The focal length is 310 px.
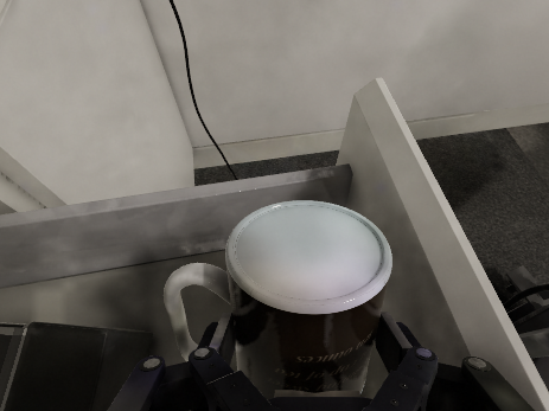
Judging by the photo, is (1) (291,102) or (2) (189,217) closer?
(2) (189,217)

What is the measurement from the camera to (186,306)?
10.93 inches

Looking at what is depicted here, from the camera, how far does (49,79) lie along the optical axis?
11.94 inches

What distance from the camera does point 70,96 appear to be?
33.7 cm

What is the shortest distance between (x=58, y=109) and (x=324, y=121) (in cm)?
92.0

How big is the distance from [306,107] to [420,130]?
51.8 centimetres

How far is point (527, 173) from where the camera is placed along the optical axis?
1202 mm

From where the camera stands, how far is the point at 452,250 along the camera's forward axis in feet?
0.53

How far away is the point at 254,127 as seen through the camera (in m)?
1.09

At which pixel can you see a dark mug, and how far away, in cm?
(283, 277), 14.4 cm

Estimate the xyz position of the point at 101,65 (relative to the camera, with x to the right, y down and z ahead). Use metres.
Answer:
(-0.234, -0.189, 0.432)

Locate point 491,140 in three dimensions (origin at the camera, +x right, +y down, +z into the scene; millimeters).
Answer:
(914, -274, 1289)

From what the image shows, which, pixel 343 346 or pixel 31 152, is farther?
pixel 31 152

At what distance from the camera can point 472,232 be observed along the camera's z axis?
3.528ft

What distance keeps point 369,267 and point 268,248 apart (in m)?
0.05

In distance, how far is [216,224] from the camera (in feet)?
0.93

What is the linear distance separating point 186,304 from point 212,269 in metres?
0.13

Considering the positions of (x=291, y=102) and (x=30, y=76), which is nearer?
(x=30, y=76)
